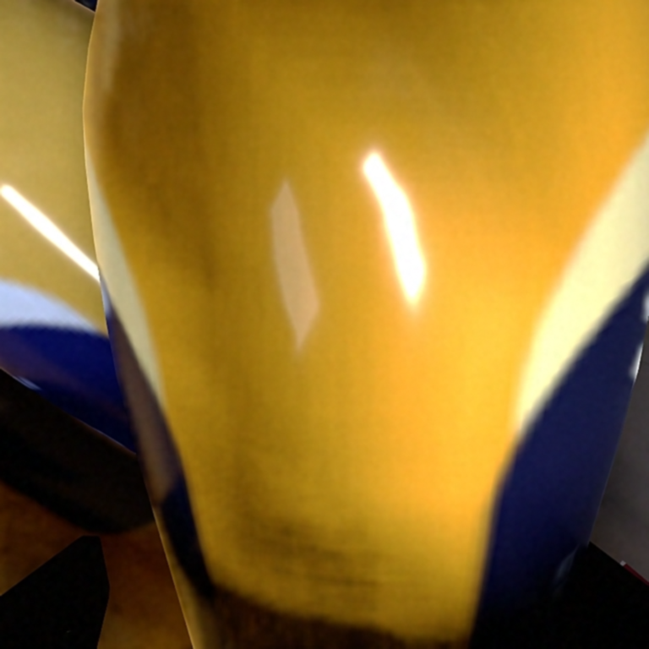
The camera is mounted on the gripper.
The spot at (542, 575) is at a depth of 2.8 in.
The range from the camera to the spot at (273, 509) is 2.5 in.
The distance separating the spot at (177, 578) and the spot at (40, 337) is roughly 1.9 in.
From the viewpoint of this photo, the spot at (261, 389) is 2.2 in away.
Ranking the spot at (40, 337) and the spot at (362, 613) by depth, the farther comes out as the spot at (40, 337).
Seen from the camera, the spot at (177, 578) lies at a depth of 3.3 in.
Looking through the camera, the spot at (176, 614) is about 5.7 in away.
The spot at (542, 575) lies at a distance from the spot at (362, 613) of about 0.8 in.
